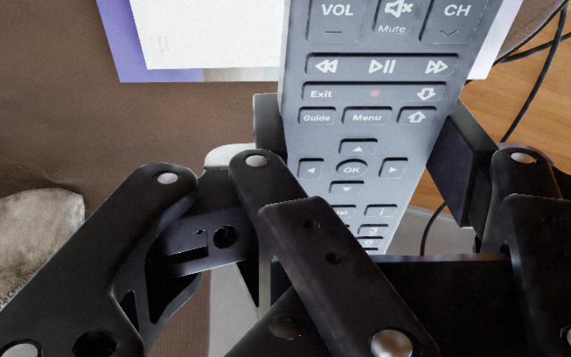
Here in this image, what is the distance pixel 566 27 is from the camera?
1.07 m

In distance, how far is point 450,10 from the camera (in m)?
0.12

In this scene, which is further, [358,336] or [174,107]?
[174,107]

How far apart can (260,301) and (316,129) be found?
5.5 cm

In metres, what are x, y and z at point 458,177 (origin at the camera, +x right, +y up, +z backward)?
(0.042, 0.000, -0.145)

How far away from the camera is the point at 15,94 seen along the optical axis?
39.7cm

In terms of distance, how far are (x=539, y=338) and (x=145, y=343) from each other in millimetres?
67

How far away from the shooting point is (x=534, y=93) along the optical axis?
122.0 cm

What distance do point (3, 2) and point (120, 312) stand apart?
30.3 cm

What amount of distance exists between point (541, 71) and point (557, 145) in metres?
0.34

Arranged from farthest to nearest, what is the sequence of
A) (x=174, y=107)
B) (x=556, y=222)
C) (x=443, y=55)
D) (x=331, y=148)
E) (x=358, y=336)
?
(x=174, y=107) > (x=331, y=148) > (x=443, y=55) > (x=556, y=222) > (x=358, y=336)

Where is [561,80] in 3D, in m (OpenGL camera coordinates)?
(0.566, 0.201, -1.213)

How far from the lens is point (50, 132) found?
43.8 centimetres

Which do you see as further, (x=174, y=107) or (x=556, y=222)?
(x=174, y=107)

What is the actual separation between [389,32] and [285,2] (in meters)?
0.02

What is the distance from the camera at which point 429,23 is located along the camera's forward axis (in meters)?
0.12

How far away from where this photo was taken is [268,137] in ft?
0.45

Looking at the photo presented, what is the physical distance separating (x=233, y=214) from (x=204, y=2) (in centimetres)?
20.6

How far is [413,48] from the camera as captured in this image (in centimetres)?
13.0

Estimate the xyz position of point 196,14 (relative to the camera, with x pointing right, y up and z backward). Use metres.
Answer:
(-0.047, 0.087, -0.305)

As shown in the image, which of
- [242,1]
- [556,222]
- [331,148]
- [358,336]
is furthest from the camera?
[242,1]

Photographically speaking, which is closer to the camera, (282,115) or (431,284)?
(431,284)

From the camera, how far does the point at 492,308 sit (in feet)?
0.30
